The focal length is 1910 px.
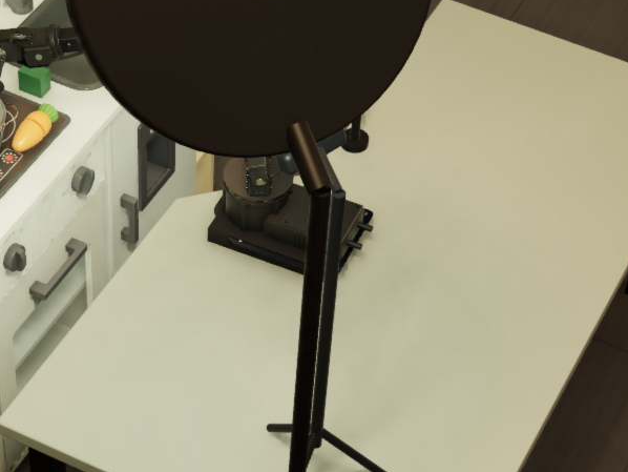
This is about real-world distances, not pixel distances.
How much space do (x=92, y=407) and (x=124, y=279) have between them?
235 millimetres

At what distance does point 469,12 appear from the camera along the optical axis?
10.409 ft

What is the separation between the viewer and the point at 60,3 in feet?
9.733

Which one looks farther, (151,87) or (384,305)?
(384,305)

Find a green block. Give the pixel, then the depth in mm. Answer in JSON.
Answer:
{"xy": [38, 85], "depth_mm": 2776}

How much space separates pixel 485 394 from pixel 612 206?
17.02 inches

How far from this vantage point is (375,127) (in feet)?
9.713

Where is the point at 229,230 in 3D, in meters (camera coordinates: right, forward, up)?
(-0.121, 2.750, 0.008)

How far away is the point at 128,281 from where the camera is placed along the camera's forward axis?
2.706 m

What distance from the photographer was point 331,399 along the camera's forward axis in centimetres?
257.6

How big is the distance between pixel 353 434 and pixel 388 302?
0.806 feet

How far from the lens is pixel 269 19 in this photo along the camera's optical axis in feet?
5.290

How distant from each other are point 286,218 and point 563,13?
135.3cm

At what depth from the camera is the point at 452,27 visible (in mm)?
3141

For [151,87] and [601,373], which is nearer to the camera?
[151,87]

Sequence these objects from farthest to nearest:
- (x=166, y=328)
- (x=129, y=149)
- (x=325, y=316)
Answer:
(x=129, y=149)
(x=166, y=328)
(x=325, y=316)

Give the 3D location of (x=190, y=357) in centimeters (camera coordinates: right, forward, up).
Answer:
(-16.8, 261.4, -16.6)

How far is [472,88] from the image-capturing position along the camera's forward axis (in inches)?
119.60

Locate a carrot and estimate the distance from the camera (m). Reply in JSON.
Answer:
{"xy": [28, 132], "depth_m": 2.687}
